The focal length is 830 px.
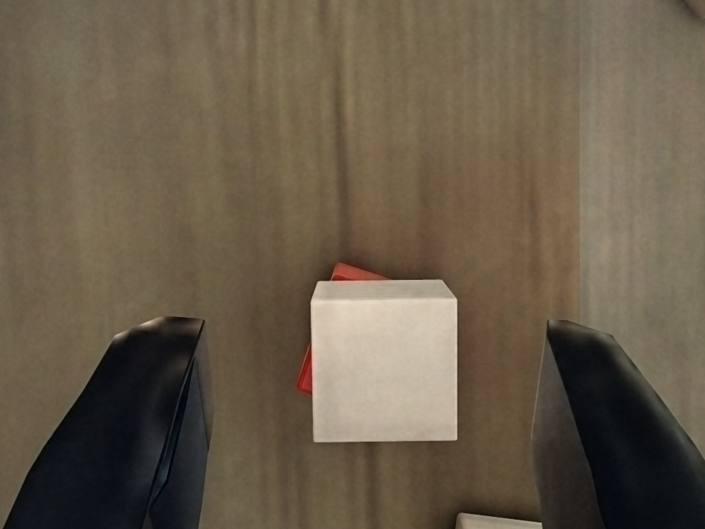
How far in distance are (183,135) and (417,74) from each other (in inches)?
2.44

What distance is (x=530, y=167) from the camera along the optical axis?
0.214 m

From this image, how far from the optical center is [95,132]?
0.213 m

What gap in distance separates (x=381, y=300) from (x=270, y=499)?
8.9 centimetres

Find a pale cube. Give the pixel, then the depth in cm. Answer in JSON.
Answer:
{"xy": [381, 368], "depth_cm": 16.2}

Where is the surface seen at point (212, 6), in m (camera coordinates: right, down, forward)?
(-0.035, -0.065, 0.210)

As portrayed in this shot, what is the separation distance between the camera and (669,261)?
0.710 ft

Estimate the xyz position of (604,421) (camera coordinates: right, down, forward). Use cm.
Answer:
(3.2, 2.0, 10.6)

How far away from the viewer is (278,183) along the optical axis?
0.215 metres

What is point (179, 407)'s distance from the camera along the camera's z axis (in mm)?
111

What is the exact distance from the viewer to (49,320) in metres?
0.219

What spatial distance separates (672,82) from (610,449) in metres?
0.138

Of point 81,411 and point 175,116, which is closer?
point 81,411

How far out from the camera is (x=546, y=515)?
0.402ft

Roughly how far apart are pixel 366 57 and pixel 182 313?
82mm

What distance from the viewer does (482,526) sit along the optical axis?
0.708ft

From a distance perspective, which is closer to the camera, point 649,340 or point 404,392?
point 404,392

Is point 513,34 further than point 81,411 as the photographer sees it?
Yes
